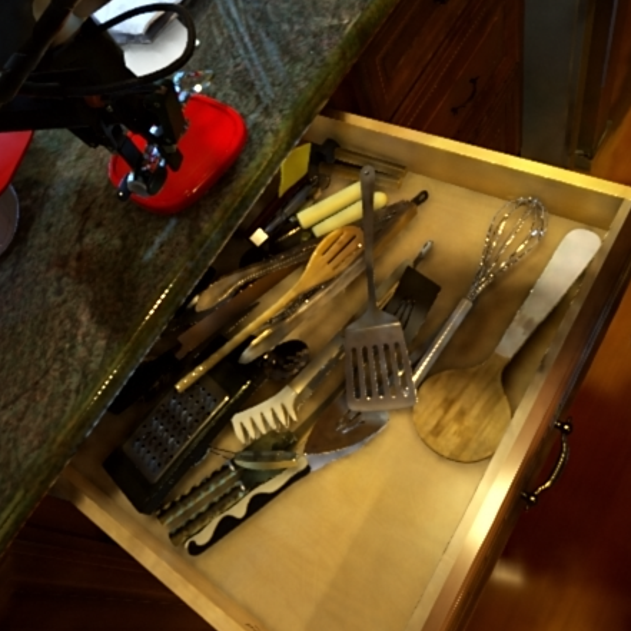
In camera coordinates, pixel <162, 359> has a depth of 769 millimeters.
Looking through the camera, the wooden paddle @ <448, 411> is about 656 millimeters away.
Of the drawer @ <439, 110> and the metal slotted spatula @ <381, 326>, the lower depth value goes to the metal slotted spatula.
